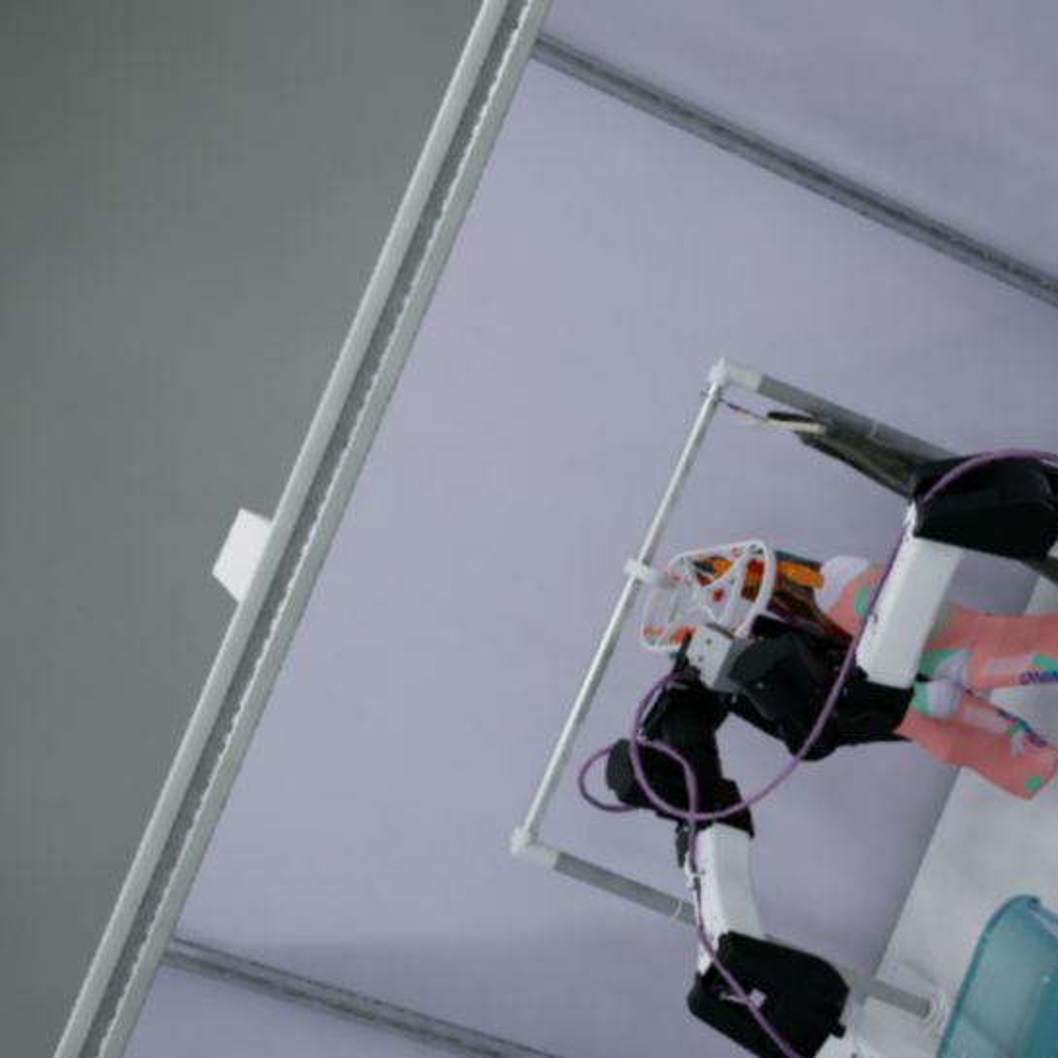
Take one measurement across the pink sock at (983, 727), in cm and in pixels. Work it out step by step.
Actual size ≈ 8.2 cm
Opposite edges: (964, 766), (995, 706)
Size in pixels = √((995 − 964)² + (766 − 706)²) = 68 px
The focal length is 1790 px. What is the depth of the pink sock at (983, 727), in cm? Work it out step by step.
Depth = focal length × actual size / size in pixels = 1790 × 8.2 / 68 = 215.9 cm
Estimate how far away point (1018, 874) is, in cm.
218.5
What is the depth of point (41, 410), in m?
3.17
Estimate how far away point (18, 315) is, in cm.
314.3
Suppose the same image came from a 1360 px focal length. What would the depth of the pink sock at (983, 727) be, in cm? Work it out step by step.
Depth = focal length × actual size / size in pixels = 1360 × 8.2 / 68 = 164.0 cm
